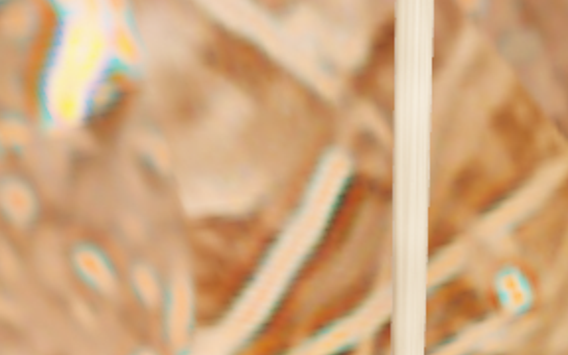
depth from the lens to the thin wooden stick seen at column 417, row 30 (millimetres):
115
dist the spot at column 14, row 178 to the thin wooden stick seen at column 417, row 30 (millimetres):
101
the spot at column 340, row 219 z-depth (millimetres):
174
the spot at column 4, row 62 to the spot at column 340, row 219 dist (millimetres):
74
